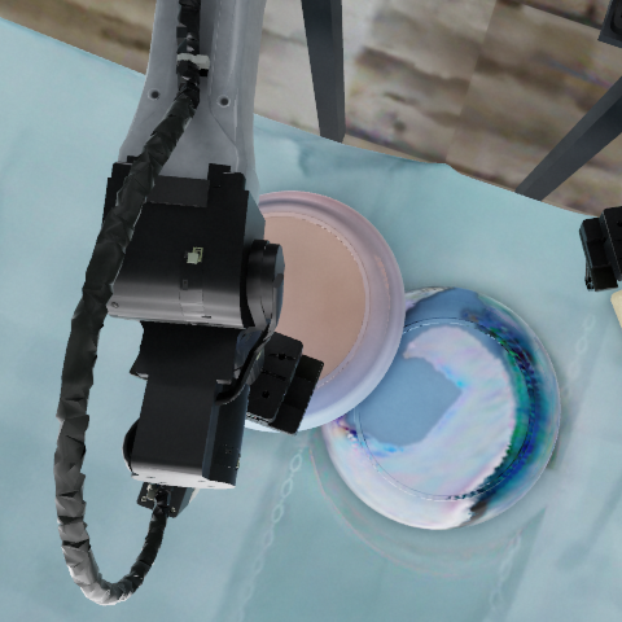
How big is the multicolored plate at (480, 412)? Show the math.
Real span ≈ 24.8 cm
Edge pixels: (387, 518), (516, 313)
Span in pixels = √((516 − 387)² + (518 − 313)²) = 242 px
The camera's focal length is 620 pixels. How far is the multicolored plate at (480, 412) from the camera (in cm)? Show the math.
Depth = focal length × real span / span in pixels = 620 × 24.8 / 242 = 63.5 cm
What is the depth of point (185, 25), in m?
0.289
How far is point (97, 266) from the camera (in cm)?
21.4
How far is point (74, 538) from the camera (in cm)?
23.2
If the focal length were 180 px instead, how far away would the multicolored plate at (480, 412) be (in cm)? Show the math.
Depth = focal length × real span / span in pixels = 180 × 24.8 / 242 = 18.4 cm
